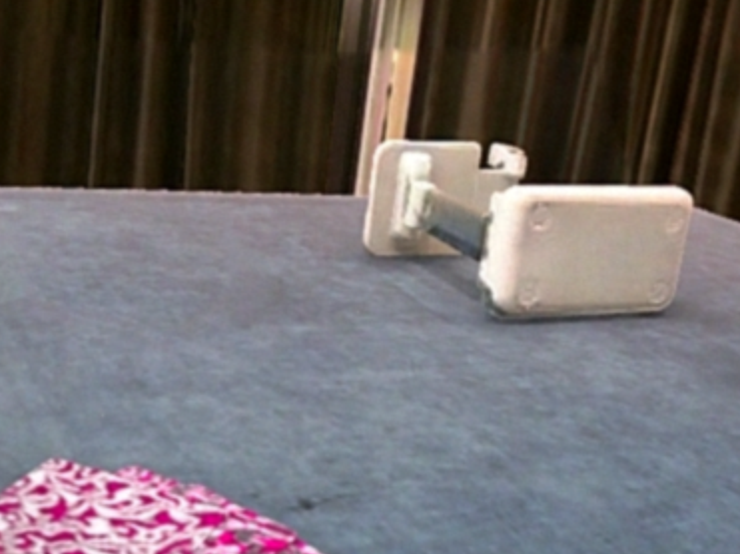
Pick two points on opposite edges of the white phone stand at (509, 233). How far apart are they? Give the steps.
Real size ~ 15.8 cm
Endpoints: (369, 199), (677, 274)
Size in the image = sqrt((677 - 369)**2 + (274 - 199)**2) = 317 px
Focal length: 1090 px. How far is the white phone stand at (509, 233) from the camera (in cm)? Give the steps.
Distance = focal length * real size / size in the image = 1090 * 15.8 / 317 = 54.3 cm
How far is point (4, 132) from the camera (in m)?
0.992
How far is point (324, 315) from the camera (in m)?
0.489
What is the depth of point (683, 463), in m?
0.375
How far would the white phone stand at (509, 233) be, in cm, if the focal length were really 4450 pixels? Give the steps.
Distance = focal length * real size / size in the image = 4450 * 15.8 / 317 = 221.8 cm
